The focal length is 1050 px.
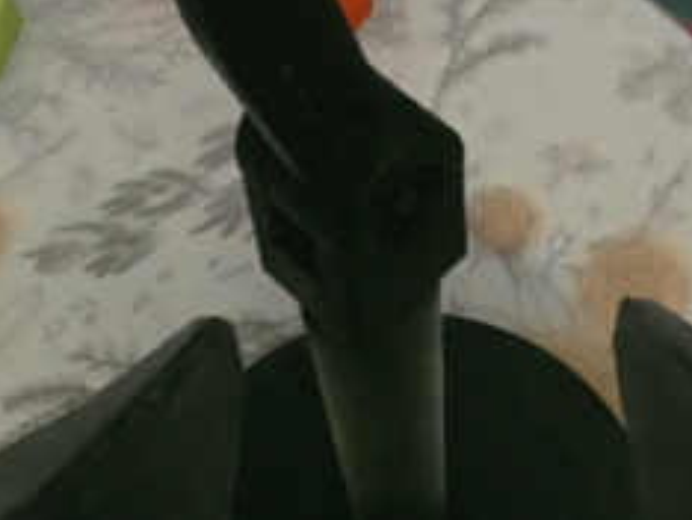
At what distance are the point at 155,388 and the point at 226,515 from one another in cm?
3.0

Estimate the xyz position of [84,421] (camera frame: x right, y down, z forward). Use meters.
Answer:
(-0.025, 0.016, 0.106)

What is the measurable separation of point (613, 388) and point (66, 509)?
18.0 cm

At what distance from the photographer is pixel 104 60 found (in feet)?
1.04

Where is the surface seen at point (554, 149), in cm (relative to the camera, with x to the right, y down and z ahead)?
(5.8, -3.1, 28.6)

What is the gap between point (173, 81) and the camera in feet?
1.02

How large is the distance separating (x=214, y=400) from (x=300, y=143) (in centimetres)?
5.4

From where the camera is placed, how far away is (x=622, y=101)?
0.29 meters

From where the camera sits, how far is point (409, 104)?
0.332 feet

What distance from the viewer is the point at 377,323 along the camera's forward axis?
0.379ft

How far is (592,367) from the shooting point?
251mm

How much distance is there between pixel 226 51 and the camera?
0.08 m

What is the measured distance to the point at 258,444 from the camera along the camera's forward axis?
0.23 meters

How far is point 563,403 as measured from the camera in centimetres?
22.8

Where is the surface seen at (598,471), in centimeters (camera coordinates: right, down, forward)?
(5.4, 4.5, 21.9)
